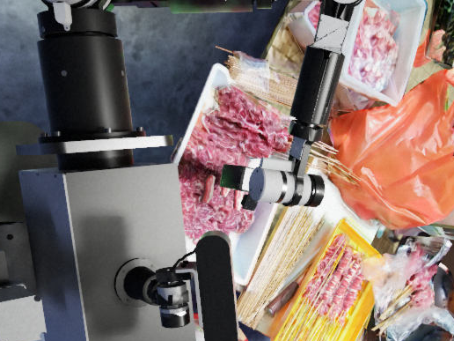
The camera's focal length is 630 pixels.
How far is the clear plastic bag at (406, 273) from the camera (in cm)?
156.8
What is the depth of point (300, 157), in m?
1.010
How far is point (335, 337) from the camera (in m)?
1.562
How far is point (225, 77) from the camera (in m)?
1.299
